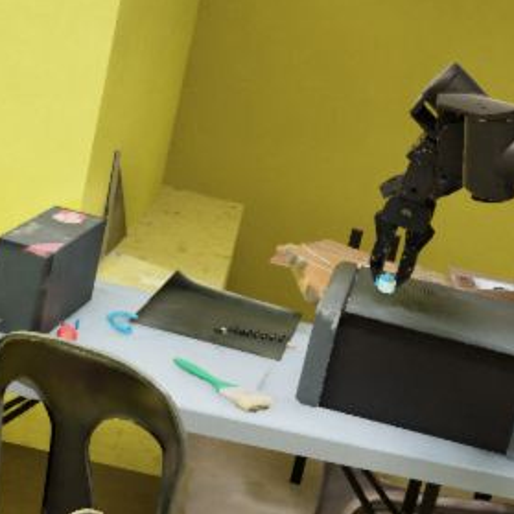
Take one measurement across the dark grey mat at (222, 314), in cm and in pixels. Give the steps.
True span ≈ 27.3 cm
Endpoints: (153, 295), (294, 334)
Span in the image = √((294 − 153)² + (334 − 295)²) = 146 px
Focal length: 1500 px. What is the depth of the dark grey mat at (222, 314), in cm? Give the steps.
Distance from the camera = focal length × true span / span in the image = 1500 × 27.3 / 146 = 280.5 cm
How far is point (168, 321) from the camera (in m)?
2.684
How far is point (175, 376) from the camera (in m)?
2.425
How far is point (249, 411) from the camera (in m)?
2.346
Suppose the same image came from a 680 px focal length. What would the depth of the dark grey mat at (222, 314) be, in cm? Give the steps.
Distance from the camera = focal length × true span / span in the image = 680 × 27.3 / 146 = 127.2 cm
